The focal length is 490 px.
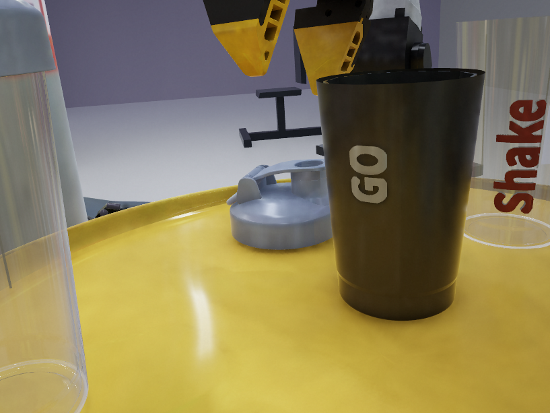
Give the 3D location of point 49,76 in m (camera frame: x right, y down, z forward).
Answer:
(-0.207, -0.119, 0.441)

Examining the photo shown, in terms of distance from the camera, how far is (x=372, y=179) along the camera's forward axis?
0.805 ft

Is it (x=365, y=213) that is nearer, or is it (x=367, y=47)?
(x=365, y=213)

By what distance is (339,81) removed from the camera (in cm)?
29.1

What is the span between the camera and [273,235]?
0.375 m

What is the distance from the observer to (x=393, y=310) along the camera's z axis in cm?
27.2

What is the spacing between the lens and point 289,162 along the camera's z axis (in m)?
0.412

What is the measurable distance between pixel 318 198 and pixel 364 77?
0.388 feet

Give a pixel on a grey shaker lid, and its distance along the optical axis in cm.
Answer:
(280, 211), 37.9 cm

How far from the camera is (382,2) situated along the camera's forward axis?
51.9 centimetres

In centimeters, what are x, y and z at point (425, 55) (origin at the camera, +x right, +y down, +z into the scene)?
(16.1, -16.1, 51.7)

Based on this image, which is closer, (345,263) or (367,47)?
(345,263)

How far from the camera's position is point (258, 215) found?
1.247 feet

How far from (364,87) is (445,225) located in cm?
8.4

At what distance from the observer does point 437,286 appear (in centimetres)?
26.8

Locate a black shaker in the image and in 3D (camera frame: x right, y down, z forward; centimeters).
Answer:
(412, 251), at (7.2, 2.4, 25.6)

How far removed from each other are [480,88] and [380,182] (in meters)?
0.067

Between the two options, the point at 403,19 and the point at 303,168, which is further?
the point at 403,19

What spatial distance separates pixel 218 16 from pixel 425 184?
0.535ft
